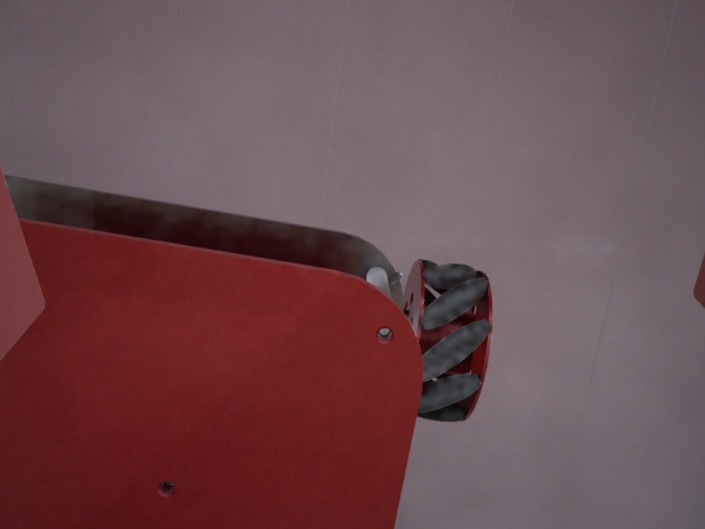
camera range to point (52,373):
41.1 centimetres
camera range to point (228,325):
40.2 centimetres
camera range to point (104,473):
42.6 centimetres
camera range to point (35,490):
42.9 centimetres
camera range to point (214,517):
43.3 centimetres
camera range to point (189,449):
42.2 centimetres
